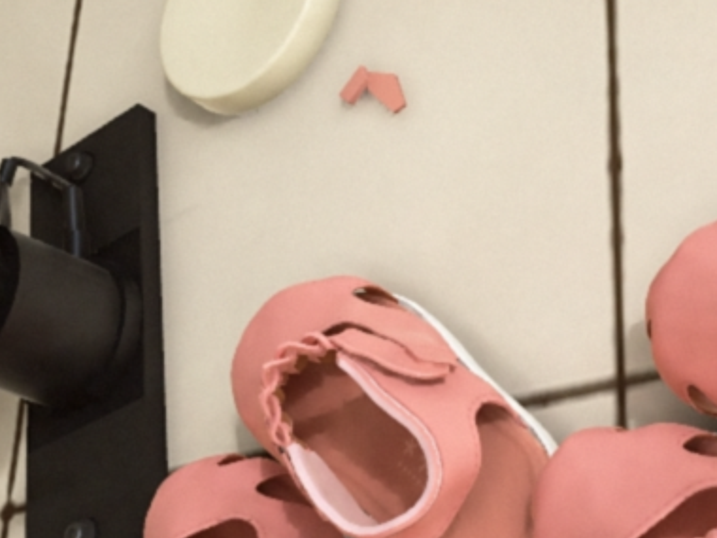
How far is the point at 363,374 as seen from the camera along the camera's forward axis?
409 mm

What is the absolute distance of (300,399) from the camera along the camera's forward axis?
0.496 meters

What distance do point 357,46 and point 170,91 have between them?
0.111 metres

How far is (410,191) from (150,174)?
15.0cm

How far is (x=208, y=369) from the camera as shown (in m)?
0.554

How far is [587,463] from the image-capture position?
37.7 centimetres

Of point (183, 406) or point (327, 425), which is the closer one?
point (327, 425)

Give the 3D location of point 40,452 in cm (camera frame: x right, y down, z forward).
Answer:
(-13.3, 7.7, 58.9)

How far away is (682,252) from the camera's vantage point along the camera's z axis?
0.380 meters

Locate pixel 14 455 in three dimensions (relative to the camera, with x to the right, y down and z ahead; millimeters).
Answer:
(-151, 82, 618)

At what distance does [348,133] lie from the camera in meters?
0.548

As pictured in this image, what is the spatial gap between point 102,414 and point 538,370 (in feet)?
0.675

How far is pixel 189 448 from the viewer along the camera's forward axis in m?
0.545

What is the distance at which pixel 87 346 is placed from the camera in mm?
560

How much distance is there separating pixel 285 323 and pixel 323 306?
0.046 feet

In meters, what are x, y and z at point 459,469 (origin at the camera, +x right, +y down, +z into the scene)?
(0.028, 0.056, 0.389)

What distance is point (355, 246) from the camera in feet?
1.717

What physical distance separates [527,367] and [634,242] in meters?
0.054

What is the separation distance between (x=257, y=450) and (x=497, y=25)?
0.594 ft
